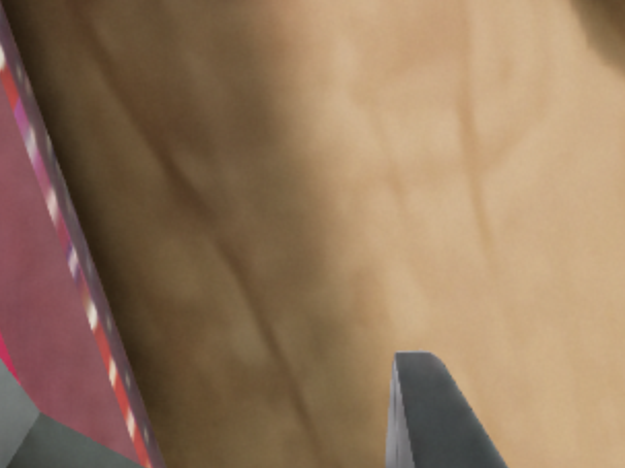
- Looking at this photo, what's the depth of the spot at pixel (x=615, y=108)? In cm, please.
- About 19 centimetres.
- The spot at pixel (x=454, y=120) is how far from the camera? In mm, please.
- About 189 millimetres.
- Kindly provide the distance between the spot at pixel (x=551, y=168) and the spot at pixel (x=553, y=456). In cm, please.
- About 4 centimetres.
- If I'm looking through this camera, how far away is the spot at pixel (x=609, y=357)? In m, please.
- About 0.20 metres.
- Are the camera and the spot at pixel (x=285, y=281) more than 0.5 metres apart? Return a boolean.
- False
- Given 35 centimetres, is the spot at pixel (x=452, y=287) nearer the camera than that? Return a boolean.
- True
